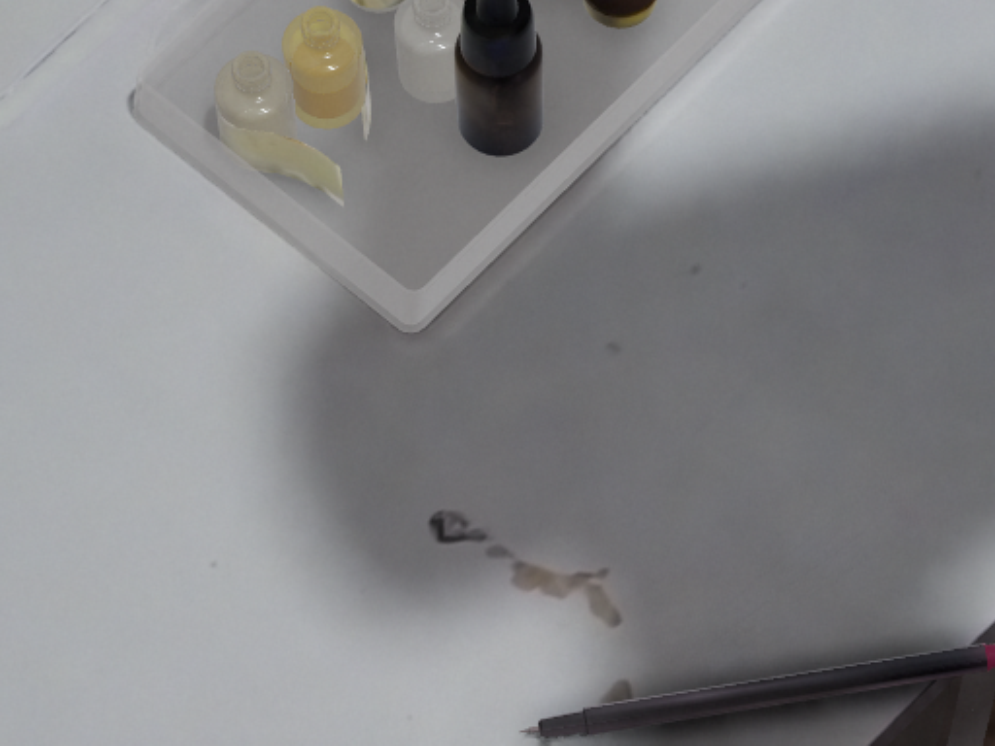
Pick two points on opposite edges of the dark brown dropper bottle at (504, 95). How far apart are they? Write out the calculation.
Actual size ≈ 2.8 cm
Endpoints: (454, 95), (543, 95)
Size in the image = 543 − 454 = 89 px
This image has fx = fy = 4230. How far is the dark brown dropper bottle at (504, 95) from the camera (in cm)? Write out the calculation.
Distance from the camera = focal length × actual size ÷ size in the image = 4230 × 2.8 ÷ 89 = 133.1 cm
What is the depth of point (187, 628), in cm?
130.3
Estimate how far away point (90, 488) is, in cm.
132.3
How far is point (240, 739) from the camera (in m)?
1.287
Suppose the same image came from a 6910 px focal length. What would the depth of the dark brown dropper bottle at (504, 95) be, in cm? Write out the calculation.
Distance from the camera = focal length × actual size ÷ size in the image = 6910 × 2.8 ÷ 89 = 217.4 cm
